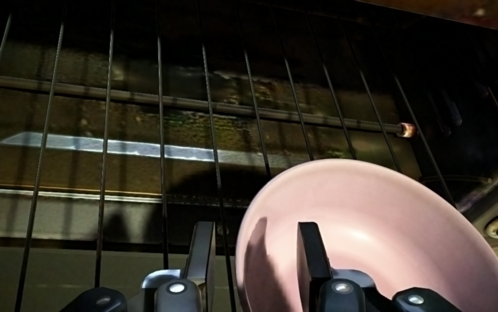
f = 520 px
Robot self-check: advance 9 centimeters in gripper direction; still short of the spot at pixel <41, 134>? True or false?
True.
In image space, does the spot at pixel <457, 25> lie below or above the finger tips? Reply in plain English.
The spot at pixel <457, 25> appears above the finger tips in the photo.
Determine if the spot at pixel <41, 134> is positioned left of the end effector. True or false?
True.
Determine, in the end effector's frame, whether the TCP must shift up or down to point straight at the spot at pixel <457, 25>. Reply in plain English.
For pointing at the spot at pixel <457, 25>, the required vertical shift in the gripper frame is up.
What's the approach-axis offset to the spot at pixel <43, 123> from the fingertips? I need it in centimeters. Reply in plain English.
The along-axis distance from the fingertips to the spot at pixel <43, 123> works out to 15.1 centimeters.
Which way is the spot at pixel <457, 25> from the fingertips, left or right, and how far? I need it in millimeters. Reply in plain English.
Centering the tool tip on the spot at pixel <457, 25> calls for a sideways translation of 149 millimeters right.
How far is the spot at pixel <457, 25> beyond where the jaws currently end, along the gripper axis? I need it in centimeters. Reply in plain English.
Projected onto the approach axis, the distance from the fingertips to the spot at pixel <457, 25> comes to 22.2 centimeters.
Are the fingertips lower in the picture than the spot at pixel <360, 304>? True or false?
False.
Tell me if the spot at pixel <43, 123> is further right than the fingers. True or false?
False.
